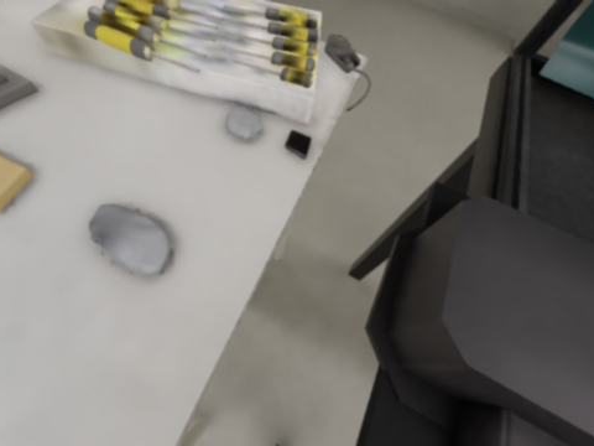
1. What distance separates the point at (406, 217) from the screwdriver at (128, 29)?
580 millimeters
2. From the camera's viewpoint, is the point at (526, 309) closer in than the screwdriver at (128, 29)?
Yes
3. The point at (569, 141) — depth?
286 millimeters
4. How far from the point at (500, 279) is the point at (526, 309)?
13 millimeters
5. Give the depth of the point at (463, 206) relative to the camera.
117 millimeters
